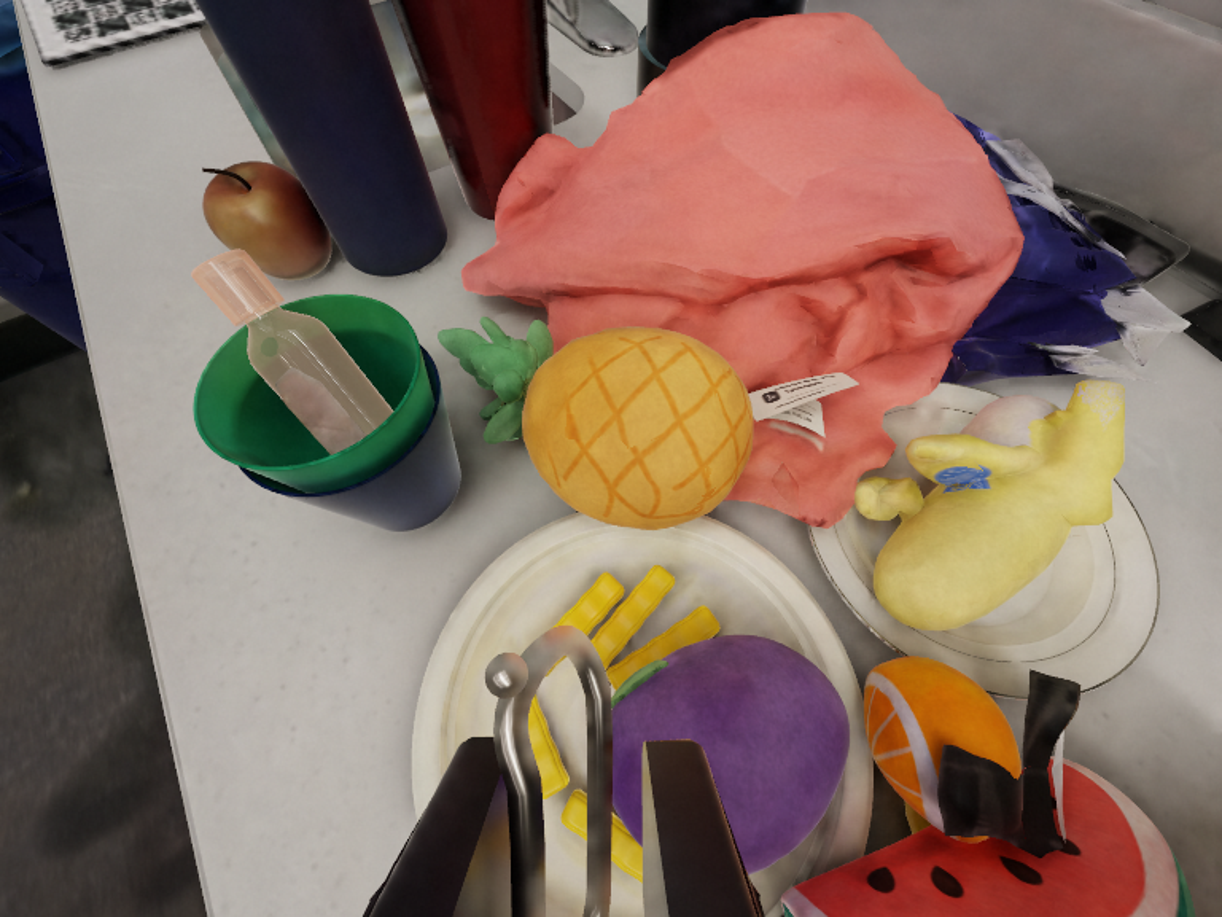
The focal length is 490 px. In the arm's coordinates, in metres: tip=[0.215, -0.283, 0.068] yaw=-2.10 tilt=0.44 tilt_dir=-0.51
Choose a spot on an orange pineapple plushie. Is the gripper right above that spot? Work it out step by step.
Orange pineapple plushie: at (592, 440)
Spot straight below the gripper: (605, 754)
Offset right in the picture ≈ -0.004 m
Offset up in the picture ≈ 0.102 m
Picture right, in the arm's axes = (cos(yaw), sin(yaw)) = (cos(-2.10), sin(-2.10)) = (-0.505, -0.863)
Picture up, in the arm's axes = (-sin(yaw), cos(yaw)) = (0.863, -0.505)
Move = offset right × picture right + offset up × picture up = -0.004 × (-0.505, -0.863) + 0.102 × (0.863, -0.505) = (0.090, -0.048) m
New position = tip + move = (0.215, -0.283) + (0.090, -0.048) = (0.305, -0.331) m
Length of the move = √(0.090² + (-0.048)²) = 0.102 m
Lined up (within 0.02 m)? 0.102 ≥ 0.02, so no
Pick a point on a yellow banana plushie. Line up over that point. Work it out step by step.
Yellow banana plushie: at (1001, 545)
Spot straight below the gripper: (605, 754)
Offset right in the picture ≈ 0.154 m
Offset up in the picture ≈ 0.070 m
Picture right, in the arm's axes = (cos(yaw), sin(yaw)) = (cos(-2.10), sin(-2.10)) = (-0.505, -0.863)
Picture up, in the arm's axes = (-sin(yaw), cos(yaw)) = (0.863, -0.505)
Move = offset right × picture right + offset up × picture up = 0.154 × (-0.505, -0.863) + 0.070 × (0.863, -0.505) = (-0.017, -0.168) m
New position = tip + move = (0.215, -0.283) + (-0.017, -0.168) = (0.198, -0.451) m
Length of the move = √((-0.017)² + (-0.168)²) = 0.169 m
Lined up to begin with (within 0.02 m)? 0.169 ≥ 0.02, so no
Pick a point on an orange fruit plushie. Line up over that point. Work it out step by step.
Orange fruit plushie: at (963, 772)
Spot straight below the gripper: (605, 754)
Offset right in the picture ≈ 0.111 m
Offset up in the picture ≈ -0.004 m
Picture right, in the arm's axes = (cos(yaw), sin(yaw)) = (cos(-2.10), sin(-2.10)) = (-0.505, -0.863)
Picture up, in the arm's axes = (-sin(yaw), cos(yaw)) = (0.863, -0.505)
Move = offset right × picture right + offset up × picture up = 0.111 × (-0.505, -0.863) + (-0.004) × (0.863, -0.505) = (-0.060, -0.094) m
New position = tip + move = (0.215, -0.283) + (-0.060, -0.094) = (0.155, -0.377) m
Length of the move = √((-0.060)² + (-0.094)²) = 0.112 m
Lined up to begin with (within 0.02 m)? 0.112 ≥ 0.02, so no
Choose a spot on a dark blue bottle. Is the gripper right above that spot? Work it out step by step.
Dark blue bottle: at (315, 93)
Spot straight below the gripper: (605, 754)
Offset right in the picture ≈ -0.139 m
Offset up in the picture ≈ 0.277 m
Picture right, in the arm's axes = (cos(yaw), sin(yaw)) = (cos(-2.10), sin(-2.10)) = (-0.505, -0.863)
Picture up, in the arm's axes = (-sin(yaw), cos(yaw)) = (0.863, -0.505)
Move = offset right × picture right + offset up × picture up = -0.139 × (-0.505, -0.863) + 0.277 × (0.863, -0.505) = (0.309, -0.020) m
New position = tip + move = (0.215, -0.283) + (0.309, -0.020) = (0.524, -0.303) m
Length of the move = √(0.309² + (-0.020)²) = 0.310 m
Lined up (within 0.02 m)? 0.310 ≥ 0.02, so no
